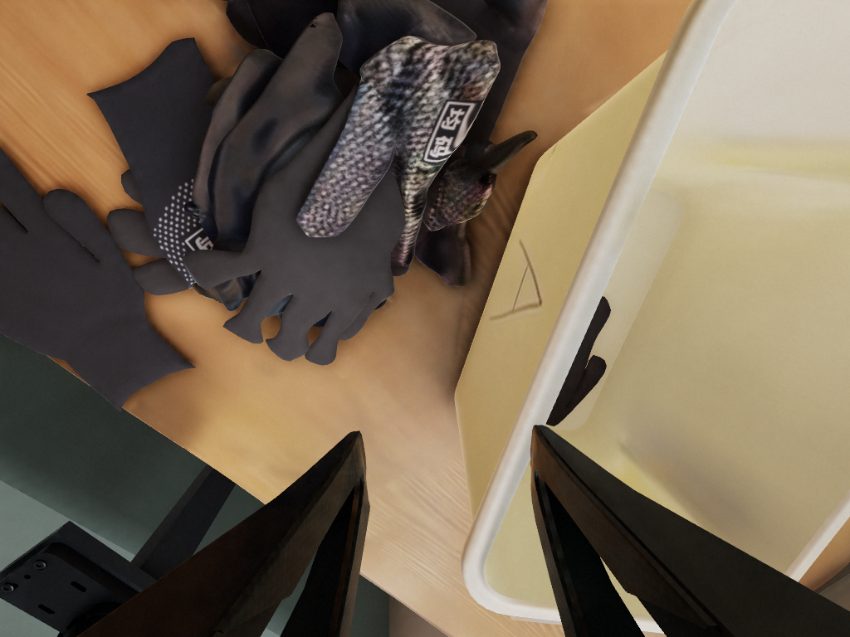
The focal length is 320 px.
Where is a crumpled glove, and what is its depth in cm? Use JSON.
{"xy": [446, 96], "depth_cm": 17.1}
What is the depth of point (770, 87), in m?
0.14
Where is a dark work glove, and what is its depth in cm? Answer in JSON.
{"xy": [80, 297], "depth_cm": 23.2}
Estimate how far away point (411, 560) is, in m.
0.34
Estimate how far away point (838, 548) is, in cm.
40.5
